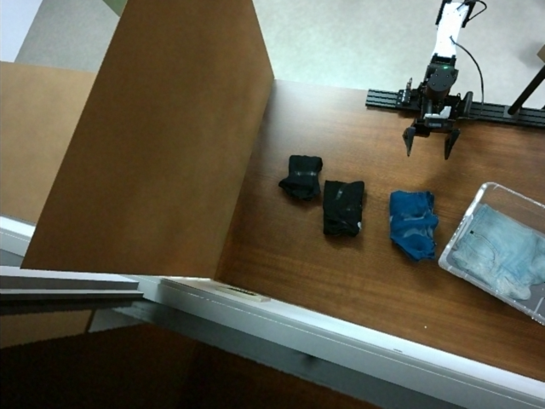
1. i need the depth for the small black folded garment located at x=302, y=169
[cm] Just the number.
118.0
2. Please report the distance between the lens and the blue folded garment located at x=412, y=211. [cm] Just the number.
103.0
3. Please report the distance between the lens and pixel x=302, y=109. [cm] Just the number.
127.3
4. What's the depth to pixel x=314, y=54, in cm? Just the number.
217.8
5. Depth of pixel x=38, y=249 from the viewer, in cm? Just the number.
47.6
6. What distance is there between the blue folded garment located at x=412, y=211 and pixel x=427, y=184, in cm? Just the number.
14.2
